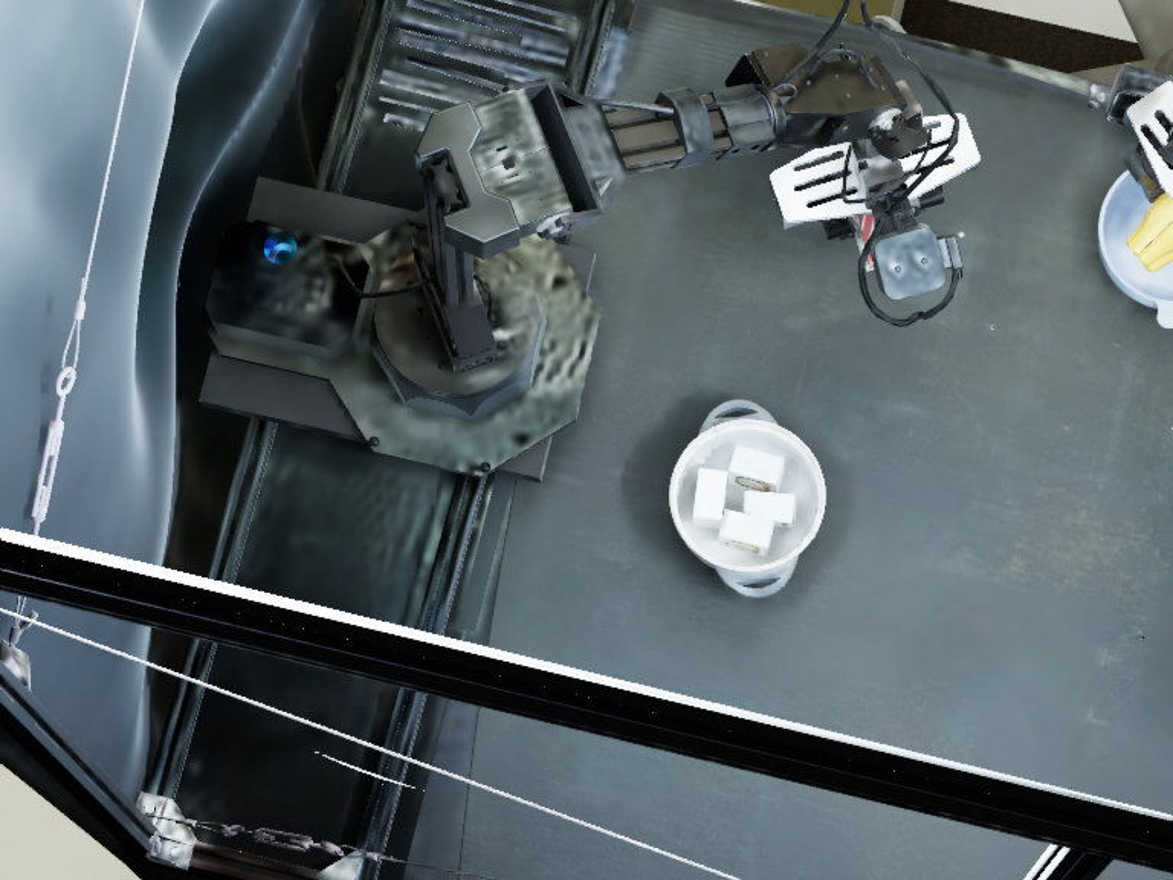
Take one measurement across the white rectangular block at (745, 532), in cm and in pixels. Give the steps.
Real span ≈ 3.9 cm
Endpoints: (721, 527), (771, 538)
Span in pixels = √((771 − 721)² + (538 − 527)²) = 51 px
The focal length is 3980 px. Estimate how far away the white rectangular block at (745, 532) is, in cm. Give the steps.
Distance from the camera = focal length × real span ÷ span in pixels = 3980 × 3.9 ÷ 51 = 304.4 cm
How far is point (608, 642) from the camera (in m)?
3.04
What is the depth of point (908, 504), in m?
3.06
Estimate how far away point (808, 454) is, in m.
3.02
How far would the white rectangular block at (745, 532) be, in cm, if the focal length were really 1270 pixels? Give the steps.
Distance from the camera = focal length × real span ÷ span in pixels = 1270 × 3.9 ÷ 51 = 97.1 cm
